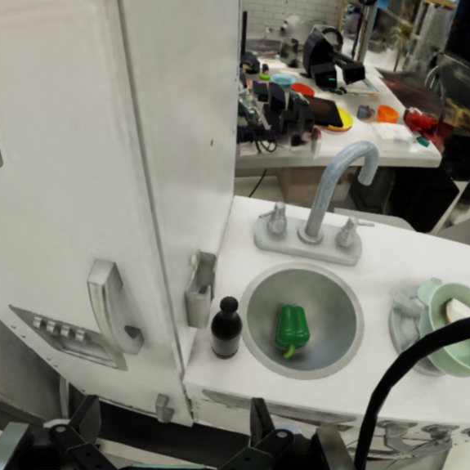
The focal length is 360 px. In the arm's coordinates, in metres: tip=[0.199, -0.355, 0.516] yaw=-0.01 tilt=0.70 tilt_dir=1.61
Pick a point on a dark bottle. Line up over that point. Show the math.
Dark bottle: at (221, 337)
Spot straight below the gripper: (198, 460)
Error right in the image ≈ 0.035 m
Error up in the image ≈ 0.092 m
Image right, in the arm's axes = (cos(yaw), sin(yaw)) = (cos(-0.01), sin(-0.01)) = (1.000, -0.010)
Image up, in the arm's axes = (-sin(yaw), cos(yaw)) = (0.010, 1.000)
Move = error right * image right + error up * image up = 0.035 * (1.000, -0.010) + 0.092 * (0.010, 1.000) = (0.036, 0.092) m
Target = tip + move = (0.199, -0.355) + (0.036, 0.092) = (0.235, -0.263) m
Length of the move = sqrt(0.036^2 + 0.092^2) = 0.099 m
Lined up to begin with (within 0.02 m)? 0.099 >= 0.02, so no
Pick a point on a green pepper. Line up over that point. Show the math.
Green pepper: at (287, 322)
Spot straight below the gripper: (198, 460)
Error right in the image ≈ 0.126 m
Error up in the image ≈ 0.147 m
Image right, in the arm's axes = (cos(yaw), sin(yaw)) = (cos(-0.01), sin(-0.01)) = (1.000, -0.010)
Image up, in the arm's axes = (-sin(yaw), cos(yaw)) = (0.010, 1.000)
Move = error right * image right + error up * image up = 0.126 * (1.000, -0.010) + 0.147 * (0.010, 1.000) = (0.127, 0.146) m
Target = tip + move = (0.199, -0.355) + (0.127, 0.146) = (0.326, -0.209) m
Length of the move = sqrt(0.127^2 + 0.146^2) = 0.194 m
Lined up to begin with (within 0.02 m)? 0.194 >= 0.02, so no
